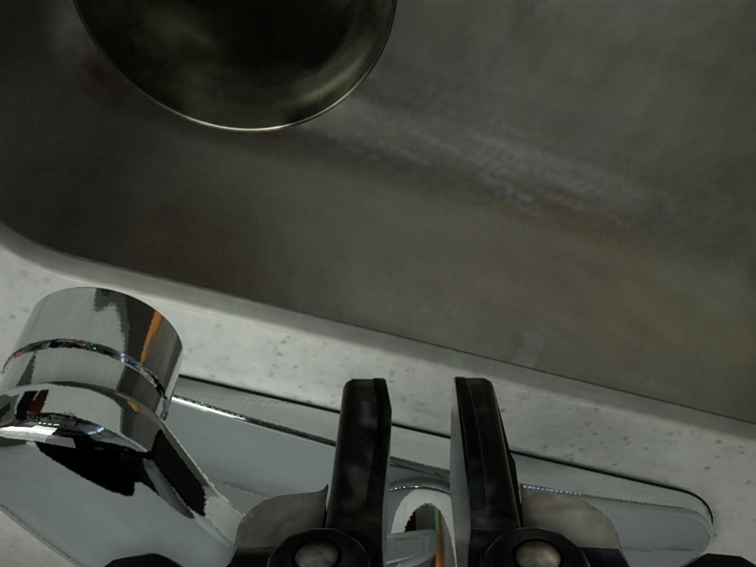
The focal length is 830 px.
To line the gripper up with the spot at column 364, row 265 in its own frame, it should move 1.8 centimeters left and 5.8 centimeters down.
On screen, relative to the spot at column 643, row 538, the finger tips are higher.
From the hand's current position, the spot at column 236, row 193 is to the left.
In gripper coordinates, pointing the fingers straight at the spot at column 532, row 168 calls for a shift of 6.2 centimeters right and 4.3 centimeters down.
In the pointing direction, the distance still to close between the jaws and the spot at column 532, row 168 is 28.0 centimeters.
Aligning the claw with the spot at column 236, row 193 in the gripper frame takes 7.3 centimeters left and 3.5 centimeters down.
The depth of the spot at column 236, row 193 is 35.1 centimeters.
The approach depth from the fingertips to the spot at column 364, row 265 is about 19.5 centimeters.
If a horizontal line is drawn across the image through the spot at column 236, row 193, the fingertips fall below it.
